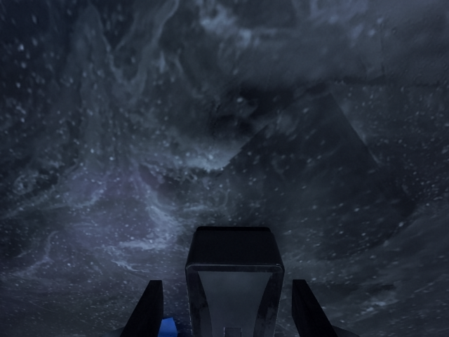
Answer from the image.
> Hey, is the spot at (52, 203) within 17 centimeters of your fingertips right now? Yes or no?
Yes.
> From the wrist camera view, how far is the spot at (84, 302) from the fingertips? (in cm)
11.8
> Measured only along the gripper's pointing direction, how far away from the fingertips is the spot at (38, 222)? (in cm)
1.1
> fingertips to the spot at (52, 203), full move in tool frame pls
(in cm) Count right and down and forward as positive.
(-10.2, -4.8, 0.7)
